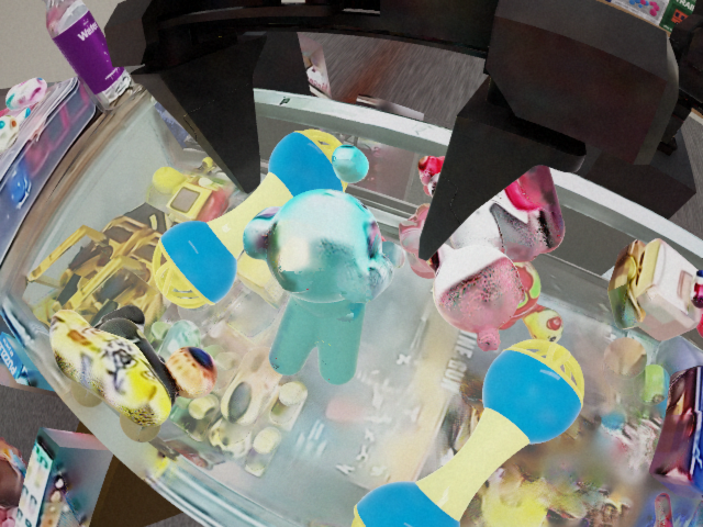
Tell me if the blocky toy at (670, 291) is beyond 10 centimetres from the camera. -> yes
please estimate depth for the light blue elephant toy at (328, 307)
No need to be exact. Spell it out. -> seventeen centimetres
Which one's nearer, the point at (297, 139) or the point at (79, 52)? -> the point at (297, 139)
